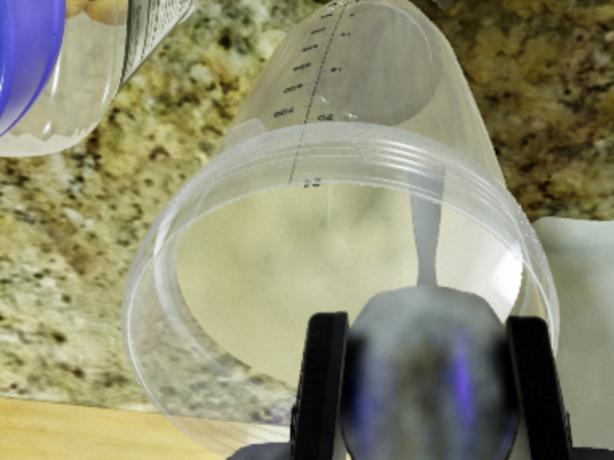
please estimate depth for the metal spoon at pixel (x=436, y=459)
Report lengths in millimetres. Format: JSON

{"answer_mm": 101}

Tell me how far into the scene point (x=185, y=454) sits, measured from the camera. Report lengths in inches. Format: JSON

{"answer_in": 26.1}

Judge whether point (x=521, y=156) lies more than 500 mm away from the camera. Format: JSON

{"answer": false}

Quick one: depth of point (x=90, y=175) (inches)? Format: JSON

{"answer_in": 14.6}

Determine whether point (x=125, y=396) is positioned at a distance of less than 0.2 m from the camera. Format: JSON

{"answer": false}

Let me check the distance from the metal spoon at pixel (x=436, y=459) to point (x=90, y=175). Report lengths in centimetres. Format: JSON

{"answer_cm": 30.6}

